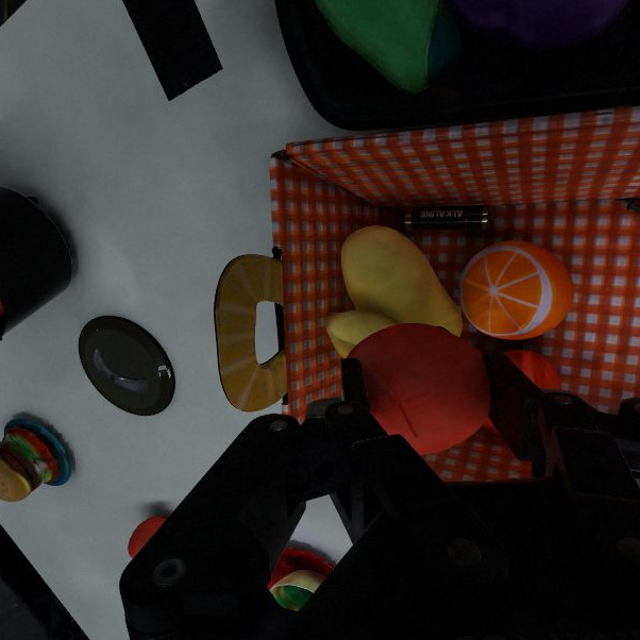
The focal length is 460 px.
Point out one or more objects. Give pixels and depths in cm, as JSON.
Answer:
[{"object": "orange", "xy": [535, 278], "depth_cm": 22.6}, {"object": "round pot lid", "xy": [124, 363], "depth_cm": 43.7}]

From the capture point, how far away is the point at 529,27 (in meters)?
0.196

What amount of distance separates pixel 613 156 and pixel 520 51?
0.314 feet

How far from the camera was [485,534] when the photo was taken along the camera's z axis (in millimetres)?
72

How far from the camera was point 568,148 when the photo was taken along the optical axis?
183 mm

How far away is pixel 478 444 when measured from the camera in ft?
0.858

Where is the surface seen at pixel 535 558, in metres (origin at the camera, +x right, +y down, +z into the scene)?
(0.036, 0.040, 0.076)

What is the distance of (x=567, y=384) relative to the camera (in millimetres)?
266

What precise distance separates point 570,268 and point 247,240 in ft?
0.725

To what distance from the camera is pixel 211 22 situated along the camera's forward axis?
0.294m

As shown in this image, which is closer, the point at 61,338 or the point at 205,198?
the point at 205,198

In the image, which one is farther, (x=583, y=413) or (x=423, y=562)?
(x=583, y=413)

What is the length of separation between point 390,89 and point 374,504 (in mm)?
250

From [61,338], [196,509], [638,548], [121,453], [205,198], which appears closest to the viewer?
[638,548]

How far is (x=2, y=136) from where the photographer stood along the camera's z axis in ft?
1.278

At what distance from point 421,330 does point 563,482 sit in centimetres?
8.5

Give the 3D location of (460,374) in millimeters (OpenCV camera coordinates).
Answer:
(48, 19, 154)

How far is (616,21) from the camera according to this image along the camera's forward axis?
225 mm
